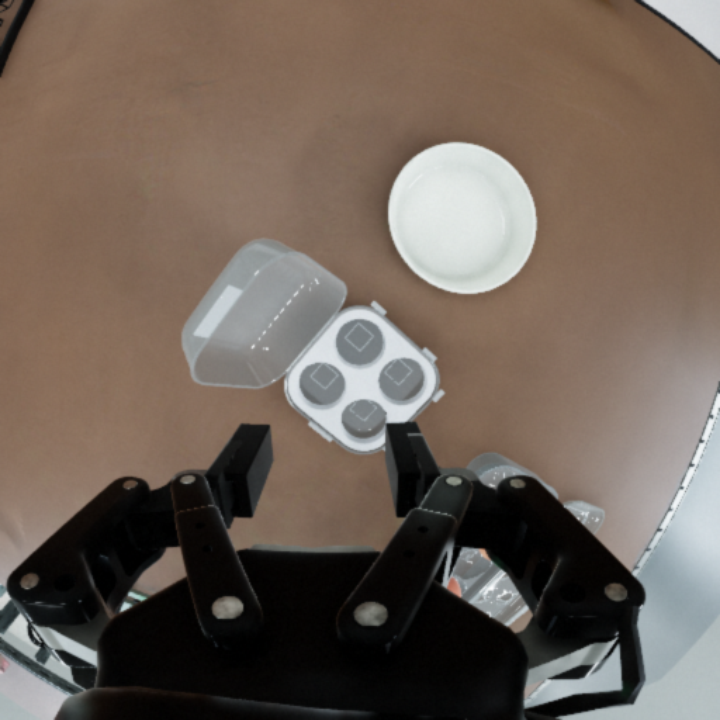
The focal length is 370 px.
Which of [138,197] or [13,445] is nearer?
[138,197]

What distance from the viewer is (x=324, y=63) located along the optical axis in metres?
0.26

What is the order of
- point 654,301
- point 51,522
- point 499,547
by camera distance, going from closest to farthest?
point 499,547 < point 654,301 < point 51,522

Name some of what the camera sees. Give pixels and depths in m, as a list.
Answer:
- white bowl [446, 232]: 0.297 m

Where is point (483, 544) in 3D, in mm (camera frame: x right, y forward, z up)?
(37, 99, -55)

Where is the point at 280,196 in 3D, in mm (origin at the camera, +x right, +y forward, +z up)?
(-67, 291, 138)

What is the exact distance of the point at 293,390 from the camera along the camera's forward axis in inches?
11.60

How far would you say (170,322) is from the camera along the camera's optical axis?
0.31 metres

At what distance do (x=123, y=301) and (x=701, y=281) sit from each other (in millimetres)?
634

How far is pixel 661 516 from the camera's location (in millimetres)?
385

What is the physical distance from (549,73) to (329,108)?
0.729 ft

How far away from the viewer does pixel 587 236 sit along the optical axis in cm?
29.9

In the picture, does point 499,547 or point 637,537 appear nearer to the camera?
point 499,547

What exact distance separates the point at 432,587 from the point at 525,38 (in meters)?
0.44

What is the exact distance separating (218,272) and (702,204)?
0.54m

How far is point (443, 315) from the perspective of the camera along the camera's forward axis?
12.46 inches

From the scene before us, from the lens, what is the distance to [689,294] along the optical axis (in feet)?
1.02

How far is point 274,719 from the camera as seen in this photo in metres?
0.02
